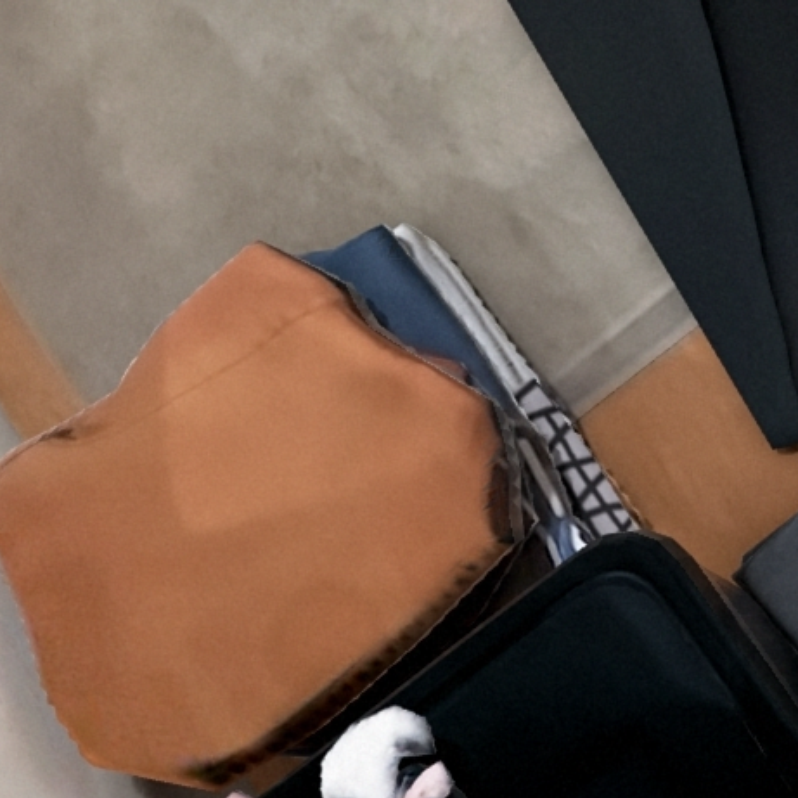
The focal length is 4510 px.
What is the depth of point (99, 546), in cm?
185.6
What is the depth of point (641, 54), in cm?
184.9
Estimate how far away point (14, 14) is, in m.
2.005
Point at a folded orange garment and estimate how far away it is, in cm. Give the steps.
Pixel: (210, 606)
Opposite edges: (43, 691), (430, 361)
Apparent size = √((430 - 43)² + (691 - 361)²) = 509 px
Physical size ≈ 20.7 cm
Depth = focal length · physical size / apparent size = 4510 · 20.7 / 509 = 183.4 cm
